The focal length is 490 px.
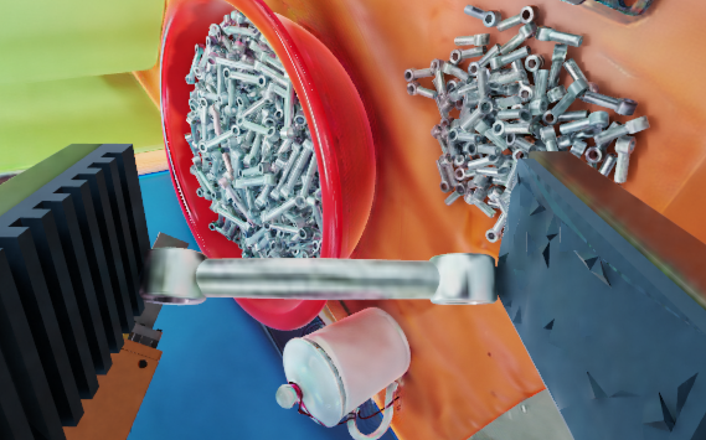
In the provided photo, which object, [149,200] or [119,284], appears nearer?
[119,284]

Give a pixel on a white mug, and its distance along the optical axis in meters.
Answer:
(370, 336), 0.482 meters

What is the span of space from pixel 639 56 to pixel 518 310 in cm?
26.5

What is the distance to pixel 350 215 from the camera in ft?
1.335

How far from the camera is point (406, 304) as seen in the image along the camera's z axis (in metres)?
0.491

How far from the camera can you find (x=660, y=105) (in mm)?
272

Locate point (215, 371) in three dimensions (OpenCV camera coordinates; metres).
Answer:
(-0.153, 0.168, 0.534)

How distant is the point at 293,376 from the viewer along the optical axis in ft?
1.546

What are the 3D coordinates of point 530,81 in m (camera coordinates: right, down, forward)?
(0.116, -0.091, 0.324)

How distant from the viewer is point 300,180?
403 millimetres

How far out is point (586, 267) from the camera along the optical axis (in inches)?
2.00

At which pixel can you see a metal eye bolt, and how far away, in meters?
(557, 37), 0.295 meters

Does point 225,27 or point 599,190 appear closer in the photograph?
point 599,190

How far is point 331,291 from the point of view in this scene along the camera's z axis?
0.074 meters

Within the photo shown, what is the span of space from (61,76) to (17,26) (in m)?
0.109

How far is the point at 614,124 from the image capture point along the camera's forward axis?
0.937ft

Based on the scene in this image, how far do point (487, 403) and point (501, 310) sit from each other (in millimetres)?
103

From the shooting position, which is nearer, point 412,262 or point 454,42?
point 412,262

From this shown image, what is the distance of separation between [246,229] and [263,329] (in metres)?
0.160
